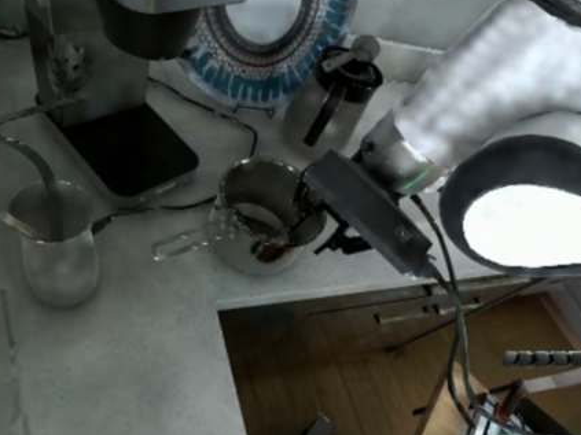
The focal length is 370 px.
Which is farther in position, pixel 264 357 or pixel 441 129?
pixel 264 357

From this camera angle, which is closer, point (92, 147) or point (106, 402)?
point (106, 402)

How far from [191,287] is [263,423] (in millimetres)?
1021

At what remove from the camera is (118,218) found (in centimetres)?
54.2

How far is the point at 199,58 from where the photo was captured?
755 mm

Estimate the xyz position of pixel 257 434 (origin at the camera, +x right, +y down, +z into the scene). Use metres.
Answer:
(-0.128, 0.796, 1.267)

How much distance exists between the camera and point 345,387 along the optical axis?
153.5 centimetres

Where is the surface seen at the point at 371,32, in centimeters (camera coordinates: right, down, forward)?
(19.2, -47.6, 106.9)

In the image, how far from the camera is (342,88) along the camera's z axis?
71.3 cm

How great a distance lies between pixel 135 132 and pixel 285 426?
3.947 feet

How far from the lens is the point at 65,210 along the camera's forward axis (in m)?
0.393

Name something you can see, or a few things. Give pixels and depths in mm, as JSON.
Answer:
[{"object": "grey container", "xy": [58, 281], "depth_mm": 376}, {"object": "steel pot", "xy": [241, 190], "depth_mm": 648}]

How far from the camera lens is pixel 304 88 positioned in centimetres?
77.6

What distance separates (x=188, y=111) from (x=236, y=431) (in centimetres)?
60.7

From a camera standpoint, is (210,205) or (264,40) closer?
(210,205)

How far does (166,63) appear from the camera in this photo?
0.831 m

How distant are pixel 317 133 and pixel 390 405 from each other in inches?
52.15

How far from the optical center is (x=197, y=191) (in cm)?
64.3
